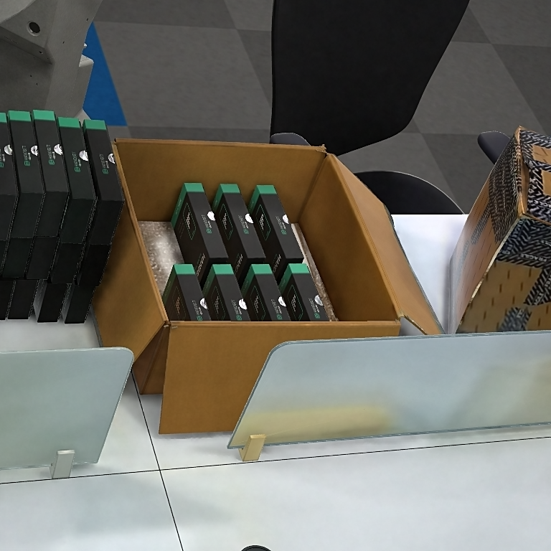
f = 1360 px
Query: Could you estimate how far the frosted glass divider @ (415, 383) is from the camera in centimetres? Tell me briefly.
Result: Depth: 238 cm.
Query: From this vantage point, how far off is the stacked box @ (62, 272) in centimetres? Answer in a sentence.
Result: It's roughly 236 cm from the lens.
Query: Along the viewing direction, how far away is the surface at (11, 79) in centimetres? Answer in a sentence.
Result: The camera is 279 cm from the surface at (11, 79).
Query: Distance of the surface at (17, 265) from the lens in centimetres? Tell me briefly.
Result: Approximately 234 cm.
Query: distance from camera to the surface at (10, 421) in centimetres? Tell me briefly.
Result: Maybe 211 cm.
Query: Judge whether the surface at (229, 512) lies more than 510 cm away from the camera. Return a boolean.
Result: false
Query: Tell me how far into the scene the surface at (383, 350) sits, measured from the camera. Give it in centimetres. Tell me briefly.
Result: Depth: 227 cm.
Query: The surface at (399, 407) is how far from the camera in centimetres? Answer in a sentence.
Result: Its depth is about 242 cm.
